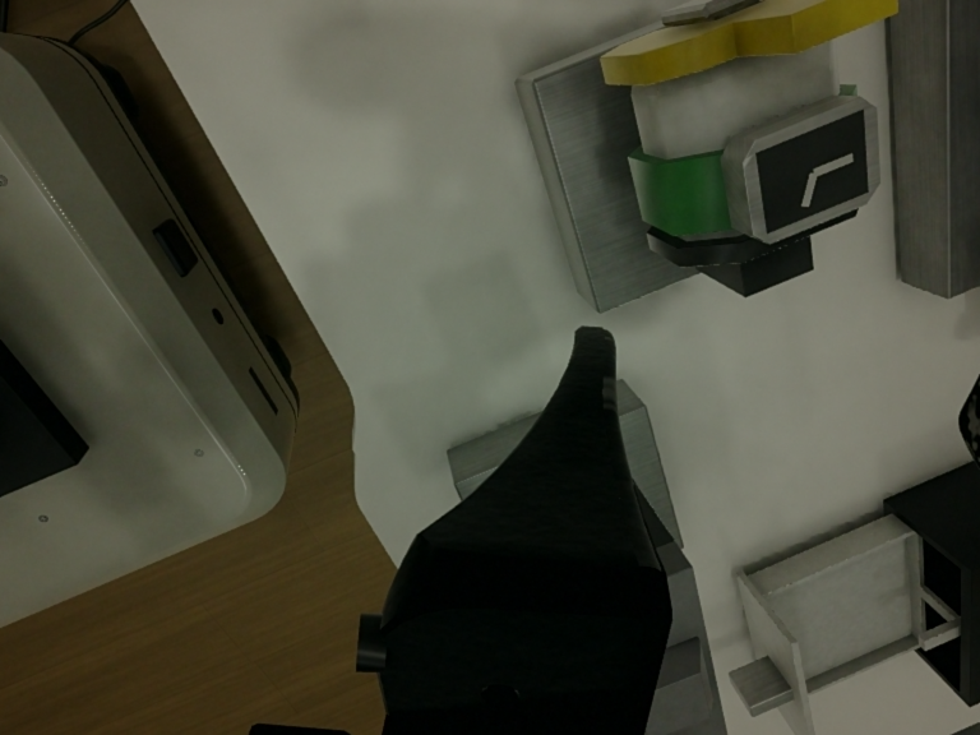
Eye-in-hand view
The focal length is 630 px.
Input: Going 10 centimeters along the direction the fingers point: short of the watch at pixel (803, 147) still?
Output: No
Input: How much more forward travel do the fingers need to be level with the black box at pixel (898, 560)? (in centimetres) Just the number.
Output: 13.9
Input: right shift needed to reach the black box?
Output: Yes
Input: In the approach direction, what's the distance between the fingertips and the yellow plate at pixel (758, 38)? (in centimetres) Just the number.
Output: 5.1
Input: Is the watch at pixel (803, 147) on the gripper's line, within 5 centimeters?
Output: Yes
